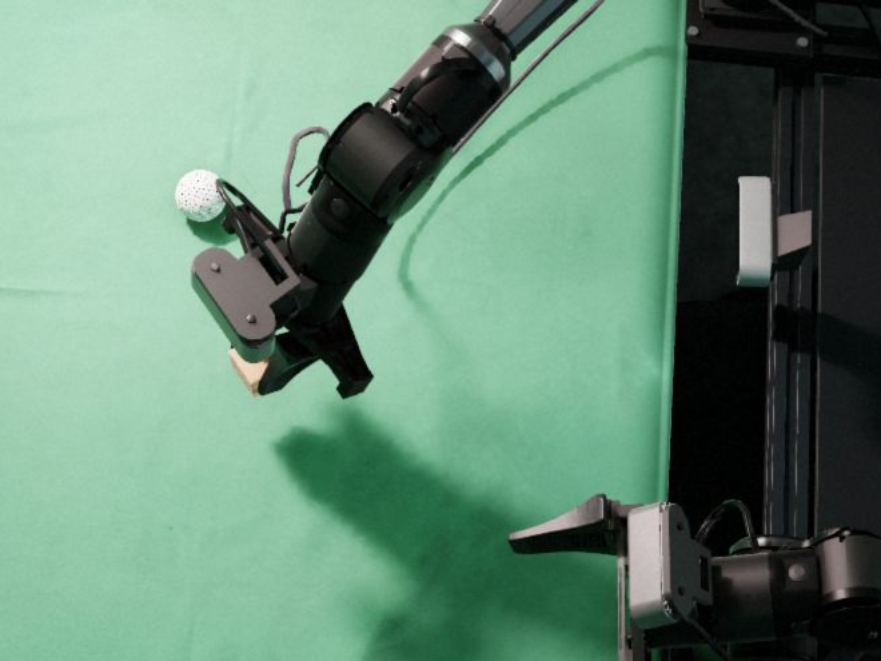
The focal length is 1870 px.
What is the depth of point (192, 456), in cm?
142.9
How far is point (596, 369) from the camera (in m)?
1.468
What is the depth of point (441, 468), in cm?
143.5
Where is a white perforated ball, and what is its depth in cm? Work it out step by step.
Location: (186, 206)
Endpoints: (191, 171), (205, 220)
Size in the image = √((205 − 191)² + (220 − 171)²) = 51 px
Actual size ≈ 4.0 cm
Distance from the camera = focal length × actual size / size in the image = 1870 × 4.0 / 51 = 146.7 cm
